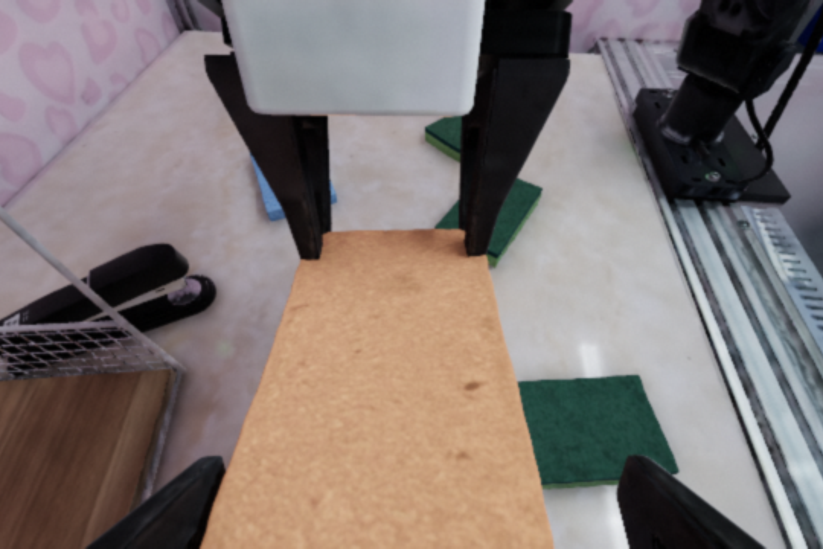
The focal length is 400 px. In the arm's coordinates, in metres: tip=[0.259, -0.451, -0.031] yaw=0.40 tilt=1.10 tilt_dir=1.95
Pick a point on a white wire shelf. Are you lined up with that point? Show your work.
White wire shelf: pixel (22, 232)
Where the gripper would land, going straight down: (420, 486)
Gap right in the picture ≈ -0.189 m
Gap up in the picture ≈ 0.112 m
Picture right, in the arm's axes = (cos(yaw), sin(yaw)) = (cos(0.40), sin(0.40)) = (0.921, 0.389)
Picture up, in the arm's axes = (-sin(yaw), cos(yaw)) = (-0.389, 0.921)
Move = gap right · picture right + gap up · picture up = -0.189 · (0.921, 0.389) + 0.112 · (-0.389, 0.921) = (-0.218, 0.030) m
Target = tip + move = (0.259, -0.451) + (-0.218, 0.030) = (0.041, -0.421) m
Length of the move = √((-0.218)² + 0.030²) = 0.220 m
Lined up (within 0.02 m)? 0.220 ≥ 0.02, so no
